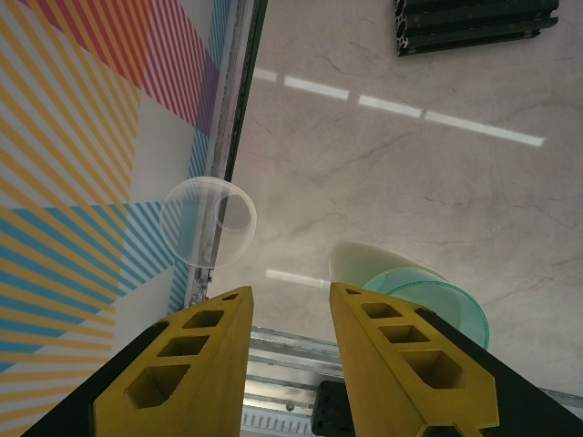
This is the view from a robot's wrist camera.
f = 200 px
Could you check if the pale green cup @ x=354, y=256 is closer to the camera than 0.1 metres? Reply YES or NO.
NO

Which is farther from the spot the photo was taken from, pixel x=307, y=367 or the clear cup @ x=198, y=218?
Farther: pixel x=307, y=367

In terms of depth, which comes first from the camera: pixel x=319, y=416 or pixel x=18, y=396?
Pretty sure it's pixel x=18, y=396.

